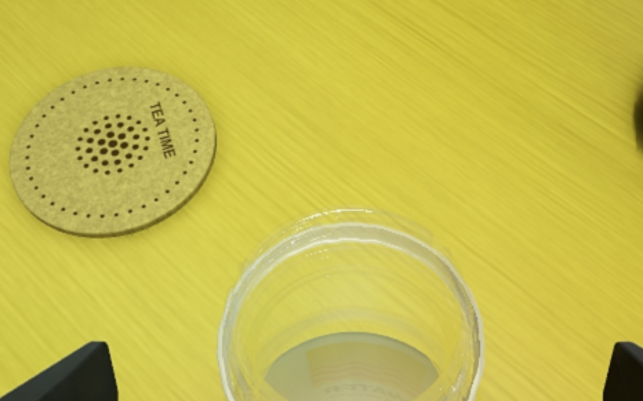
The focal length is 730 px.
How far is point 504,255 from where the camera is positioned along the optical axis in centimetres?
31.3

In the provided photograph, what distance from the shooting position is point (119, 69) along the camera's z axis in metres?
0.369

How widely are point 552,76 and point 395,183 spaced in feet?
0.336

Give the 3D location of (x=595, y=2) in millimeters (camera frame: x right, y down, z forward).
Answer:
(146, -106, 388)

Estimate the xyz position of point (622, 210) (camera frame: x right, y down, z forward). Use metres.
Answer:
(0.135, 0.004, 0.322)

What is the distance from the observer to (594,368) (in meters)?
0.285

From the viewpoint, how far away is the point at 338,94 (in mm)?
362

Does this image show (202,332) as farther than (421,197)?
No

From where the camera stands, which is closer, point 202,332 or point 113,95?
point 202,332

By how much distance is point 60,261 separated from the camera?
12.61 inches

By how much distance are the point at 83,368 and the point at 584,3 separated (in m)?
0.350

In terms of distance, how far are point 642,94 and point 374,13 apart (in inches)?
5.60

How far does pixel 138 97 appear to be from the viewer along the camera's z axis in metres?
0.359

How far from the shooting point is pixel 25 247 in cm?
32.5

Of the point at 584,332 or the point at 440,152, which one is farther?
the point at 440,152

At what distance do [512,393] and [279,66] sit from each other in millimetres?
195

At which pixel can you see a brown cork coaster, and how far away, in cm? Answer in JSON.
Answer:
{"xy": [145, 134], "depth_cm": 34.7}

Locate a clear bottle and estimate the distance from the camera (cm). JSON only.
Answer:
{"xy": [342, 393], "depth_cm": 23.2}

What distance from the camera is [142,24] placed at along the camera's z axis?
0.392 metres
